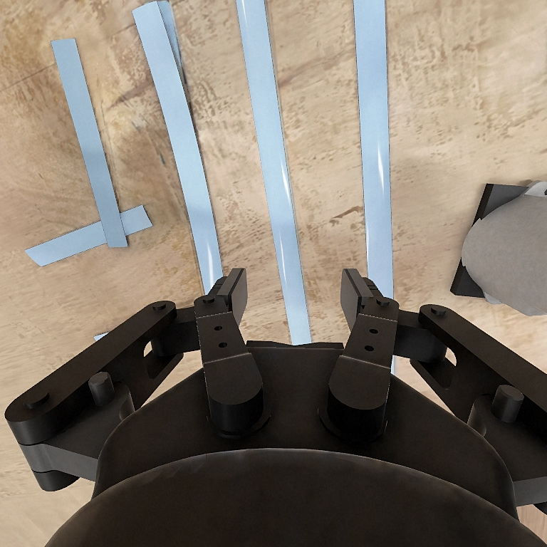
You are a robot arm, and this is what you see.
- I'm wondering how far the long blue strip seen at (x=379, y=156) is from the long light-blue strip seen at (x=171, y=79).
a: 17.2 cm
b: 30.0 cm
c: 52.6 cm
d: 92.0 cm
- b
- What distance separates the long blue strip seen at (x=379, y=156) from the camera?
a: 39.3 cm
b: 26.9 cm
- a
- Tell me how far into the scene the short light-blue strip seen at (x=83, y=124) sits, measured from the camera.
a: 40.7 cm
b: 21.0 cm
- a
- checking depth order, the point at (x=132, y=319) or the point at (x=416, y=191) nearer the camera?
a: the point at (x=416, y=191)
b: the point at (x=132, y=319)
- b
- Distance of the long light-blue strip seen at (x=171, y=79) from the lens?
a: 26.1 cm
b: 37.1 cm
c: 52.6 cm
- b
